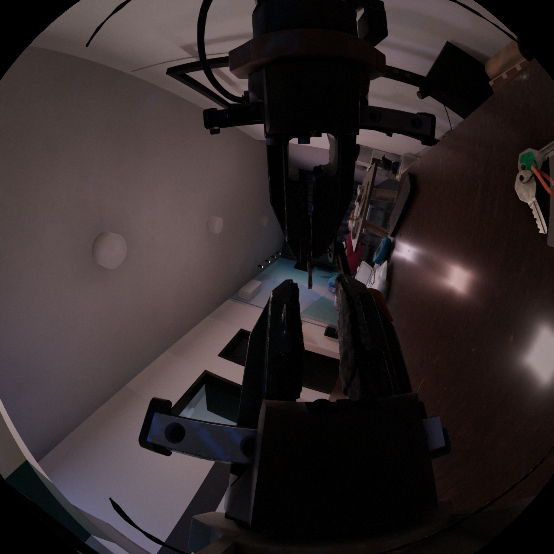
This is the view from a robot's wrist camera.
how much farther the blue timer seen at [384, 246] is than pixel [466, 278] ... 351 mm
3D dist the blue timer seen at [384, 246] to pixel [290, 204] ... 500 mm
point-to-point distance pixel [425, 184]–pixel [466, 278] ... 264 mm
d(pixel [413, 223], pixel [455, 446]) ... 403 mm
